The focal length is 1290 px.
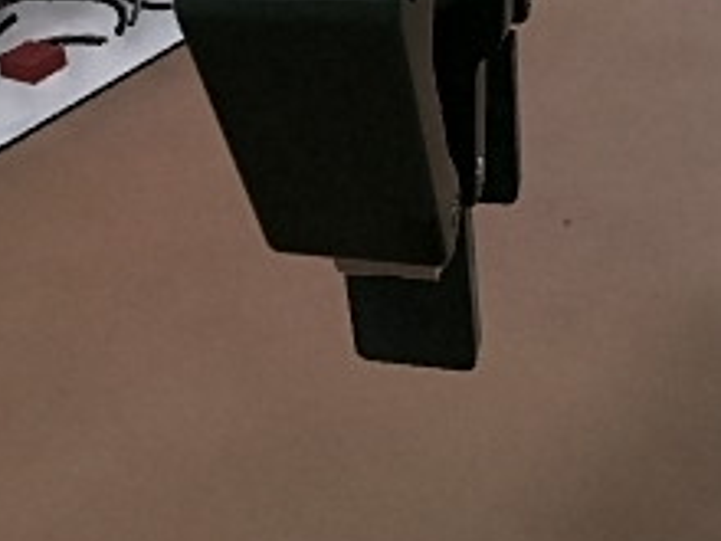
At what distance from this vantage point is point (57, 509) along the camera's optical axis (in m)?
0.530

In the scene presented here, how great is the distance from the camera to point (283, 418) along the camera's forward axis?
566mm

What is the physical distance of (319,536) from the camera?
0.519 m

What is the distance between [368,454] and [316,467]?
23 mm

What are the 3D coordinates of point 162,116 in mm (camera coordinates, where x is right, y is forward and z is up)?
(-117, 751, 91)

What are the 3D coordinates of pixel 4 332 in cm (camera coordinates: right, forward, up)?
(-17.1, 61.1, -3.1)

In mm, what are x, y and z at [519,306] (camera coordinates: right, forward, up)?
(72, 615, -16)

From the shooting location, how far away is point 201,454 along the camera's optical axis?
0.551m

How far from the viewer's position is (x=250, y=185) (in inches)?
6.85

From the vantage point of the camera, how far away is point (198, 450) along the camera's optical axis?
553 millimetres

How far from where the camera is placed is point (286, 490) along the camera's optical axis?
1.759 feet

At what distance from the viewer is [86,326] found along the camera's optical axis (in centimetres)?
61.3

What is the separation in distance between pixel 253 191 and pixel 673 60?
0.638 metres

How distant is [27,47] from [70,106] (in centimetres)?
6.2

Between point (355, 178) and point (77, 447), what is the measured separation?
0.416 meters

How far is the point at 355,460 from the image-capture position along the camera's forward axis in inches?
21.53
